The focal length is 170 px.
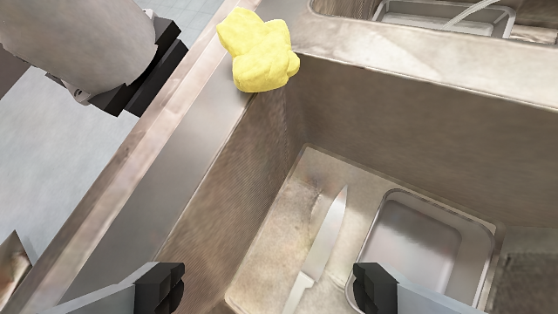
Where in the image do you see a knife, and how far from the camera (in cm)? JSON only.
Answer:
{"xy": [327, 228], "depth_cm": 40.6}

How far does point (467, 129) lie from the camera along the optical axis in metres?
0.192

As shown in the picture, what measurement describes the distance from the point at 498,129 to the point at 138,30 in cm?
44.7

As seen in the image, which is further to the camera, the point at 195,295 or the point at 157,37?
the point at 195,295

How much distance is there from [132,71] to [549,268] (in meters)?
0.669

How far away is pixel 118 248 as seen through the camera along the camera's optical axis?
19.0 cm

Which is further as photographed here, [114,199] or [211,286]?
[211,286]

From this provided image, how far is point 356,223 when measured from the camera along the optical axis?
40.6 cm

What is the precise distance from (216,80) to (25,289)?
307 millimetres

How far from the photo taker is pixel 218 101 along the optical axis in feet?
0.723

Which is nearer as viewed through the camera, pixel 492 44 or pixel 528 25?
pixel 492 44

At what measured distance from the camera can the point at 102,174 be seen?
208 millimetres

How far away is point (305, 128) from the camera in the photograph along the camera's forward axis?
406 mm

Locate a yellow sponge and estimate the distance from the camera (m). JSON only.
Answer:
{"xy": [254, 55], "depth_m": 0.179}

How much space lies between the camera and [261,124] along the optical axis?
0.808 ft

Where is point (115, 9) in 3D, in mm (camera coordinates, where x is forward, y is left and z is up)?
(222, 208, 188)

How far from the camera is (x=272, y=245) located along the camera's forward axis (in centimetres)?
43.3

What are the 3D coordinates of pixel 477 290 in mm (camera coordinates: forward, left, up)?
(289, -328, -221)

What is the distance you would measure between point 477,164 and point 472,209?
0.678ft
